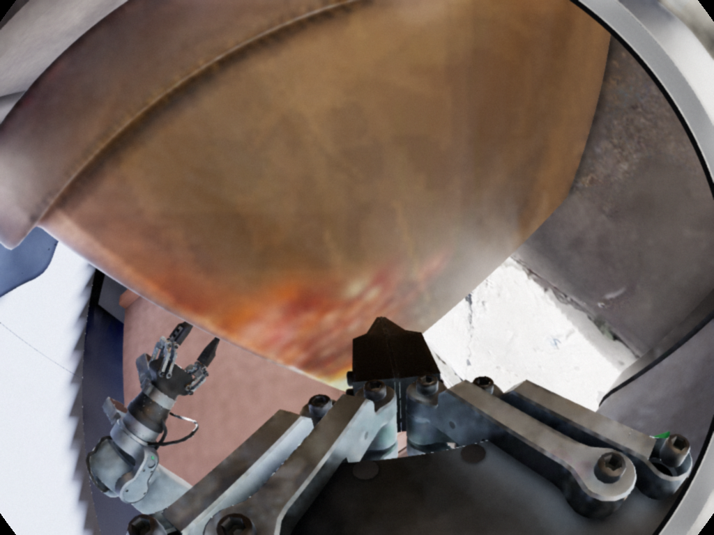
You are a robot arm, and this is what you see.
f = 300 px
[INFO] camera range to the spot at column 301, row 225 (cm): 9.6
[INFO] the spot at column 517, row 111 camera range (cm): 12.5
[INFO] depth at the spot at column 401, row 361 (cm): 8.2
